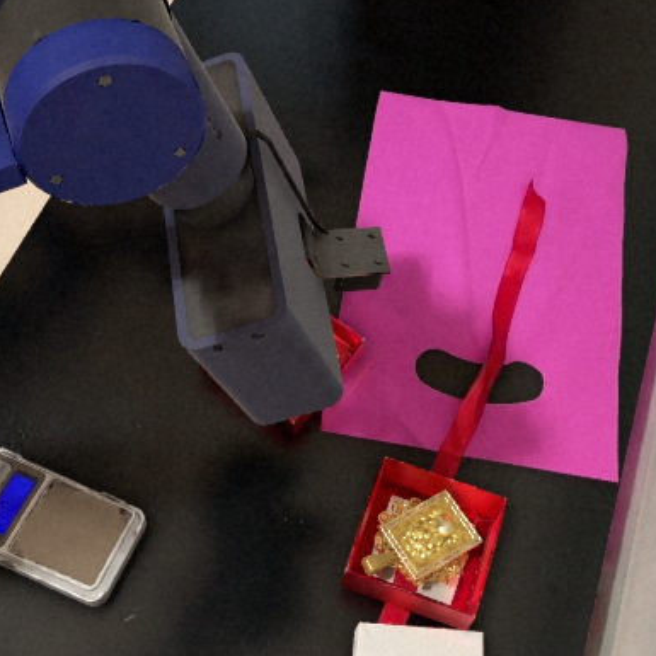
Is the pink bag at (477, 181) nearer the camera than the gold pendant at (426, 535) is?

no

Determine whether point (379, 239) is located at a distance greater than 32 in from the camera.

no

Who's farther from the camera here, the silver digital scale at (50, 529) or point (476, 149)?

point (476, 149)

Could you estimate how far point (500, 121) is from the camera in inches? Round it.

32

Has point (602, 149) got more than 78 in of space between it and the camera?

no

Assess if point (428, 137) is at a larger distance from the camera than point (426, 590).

yes

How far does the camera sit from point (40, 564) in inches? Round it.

23

